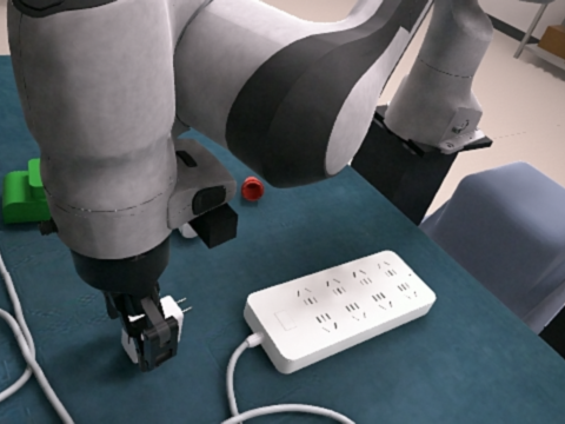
Distance of the white power strip at column 353, row 302 from the lens in inches? No need to be exact.
Answer:
23
Compared with the point at column 285, row 203, is the power strip cord at column 2, row 395 farther from the camera?
Answer:
No.
Tell me the depth offset from the point at column 159, row 88 to the point at column 251, row 273. (in inches) No need to be exact.
Answer:
14
Are the camera and the point at column 141, row 203 separated by more than 5 inches?
Answer:
Yes.
How do the point at column 443, row 141 and the point at column 20, row 141 compare, which is closer to the camera?
Answer:
point at column 20, row 141
What's the depth of the point at column 419, row 358 in this frame in inches? No need to be exact.
Answer:
23
Let me check the distance from the white power strip at column 353, row 302 to the power strip cord at column 2, row 395. (in inches) No need to be exact.
Answer:
14
